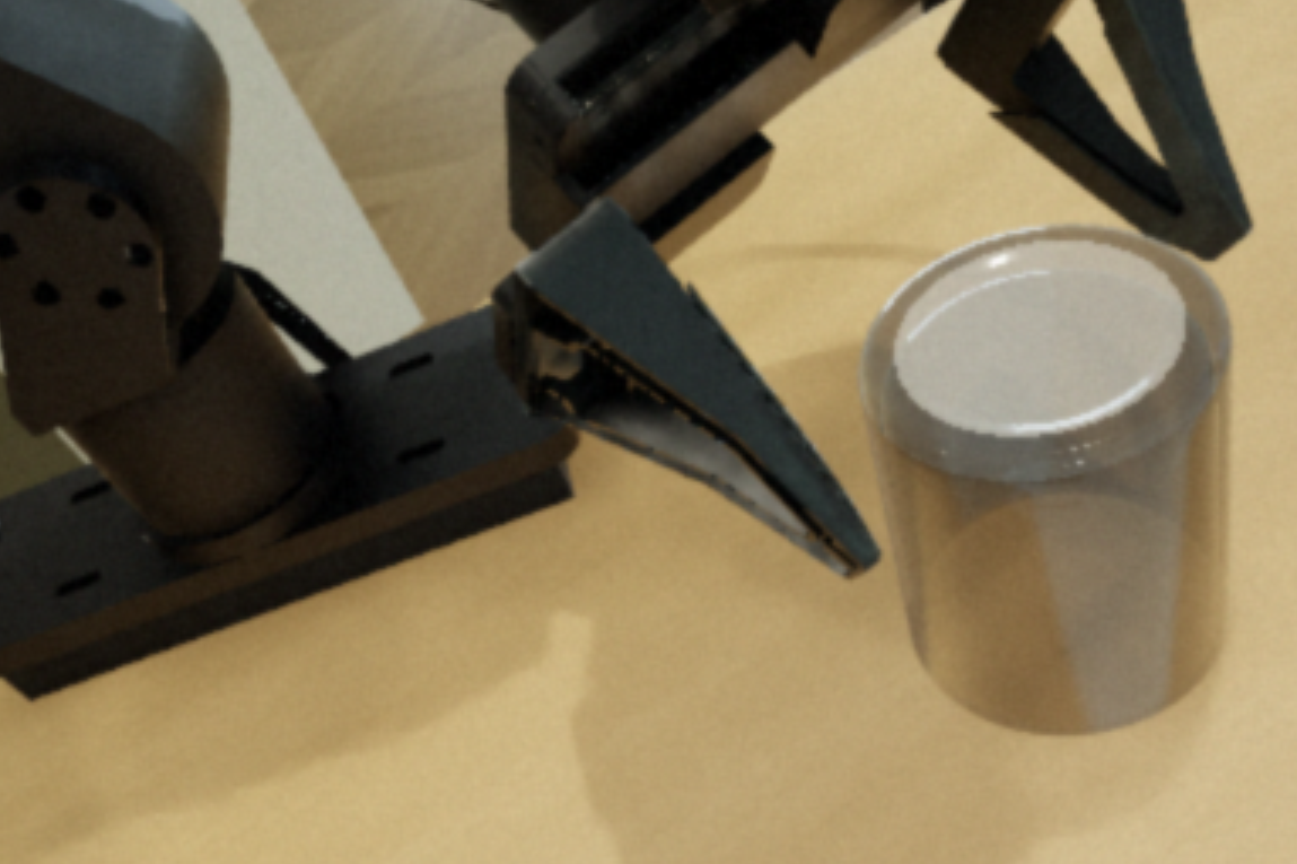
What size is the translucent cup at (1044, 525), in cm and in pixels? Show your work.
Actual span ≈ 10.6 cm
Endpoints: (1044, 227), (1044, 734)
Apparent span = 734 - 227 = 507 px
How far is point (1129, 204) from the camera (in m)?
0.264
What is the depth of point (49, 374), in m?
0.300
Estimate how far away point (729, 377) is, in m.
0.217
